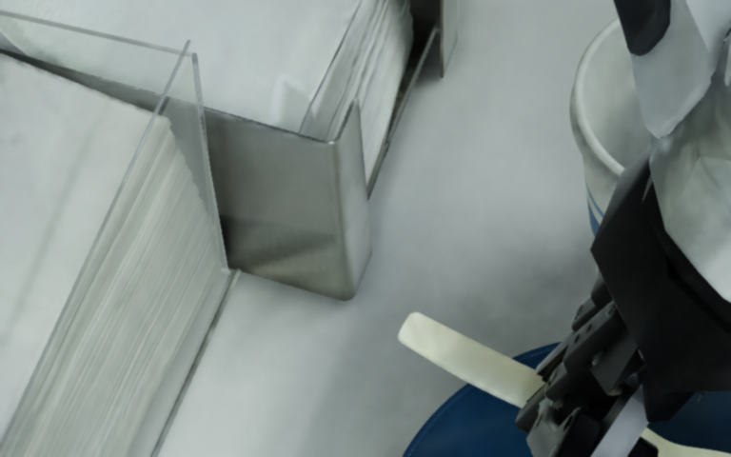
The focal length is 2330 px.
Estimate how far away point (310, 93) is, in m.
0.86
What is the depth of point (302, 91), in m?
0.86
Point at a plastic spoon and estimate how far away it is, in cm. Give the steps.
Pixel: (454, 347)
Edge pixels: (461, 378), (479, 342)
Apparent span = sqrt((479 - 461)^2 + (378 - 342)^2) = 40 px
Physical span: about 1.4 cm
Distance = focal length * physical span / apparent span = 2330 * 1.4 / 40 = 81.5 cm
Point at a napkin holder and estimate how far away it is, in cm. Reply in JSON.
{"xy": [137, 335], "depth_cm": 83.6}
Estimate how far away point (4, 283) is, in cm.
79.4
